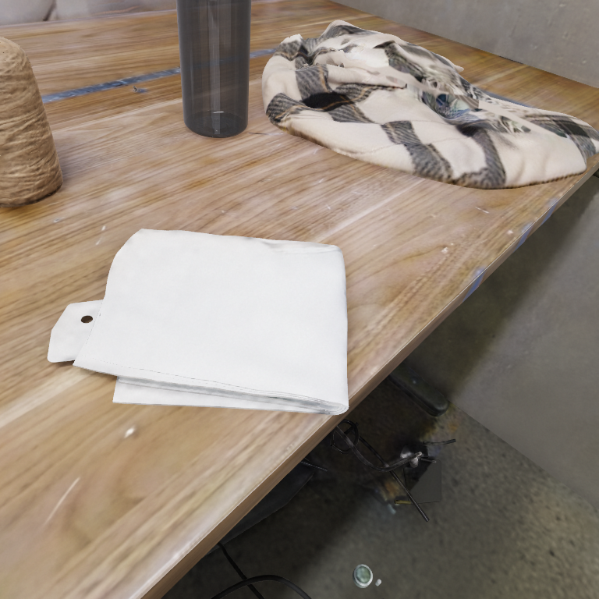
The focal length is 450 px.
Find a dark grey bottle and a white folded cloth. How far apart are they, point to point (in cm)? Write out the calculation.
Dark grey bottle: at (207, 85), depth ≈ 42.9 cm
White folded cloth: at (240, 344), depth ≈ 26.3 cm
Gap across the image ≈ 23.6 cm
Depth gap = 42.9 - 26.3 = 16.6 cm
Total distance = √(gap across the image² + depth gap²) = √(23.6² + 16.6²) = 28.9 cm
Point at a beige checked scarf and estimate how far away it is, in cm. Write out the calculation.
Pixel: (421, 113)
Opposite edges: (269, 60), (586, 170)
Size in pixels = √((586 - 269)² + (170 - 60)²) = 336 px
Physical size ≈ 40.0 cm
Depth = focal length · physical size / size in pixels = 450 · 40.0 / 336 = 53.6 cm
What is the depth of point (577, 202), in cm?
85.7
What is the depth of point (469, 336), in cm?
117.3
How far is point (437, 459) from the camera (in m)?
1.184
